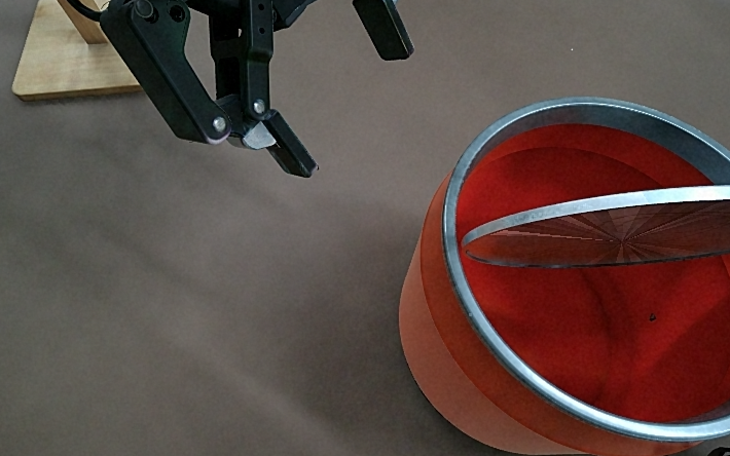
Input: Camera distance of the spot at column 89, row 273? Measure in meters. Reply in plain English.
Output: From the lens, the spot at column 89, row 273 is about 0.426 m away.
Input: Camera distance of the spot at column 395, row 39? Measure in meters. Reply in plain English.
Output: From the lens, the spot at column 395, row 39 is about 0.245 m away.
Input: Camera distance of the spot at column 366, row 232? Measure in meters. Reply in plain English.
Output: From the lens, the spot at column 366, row 232 is about 0.444 m away.
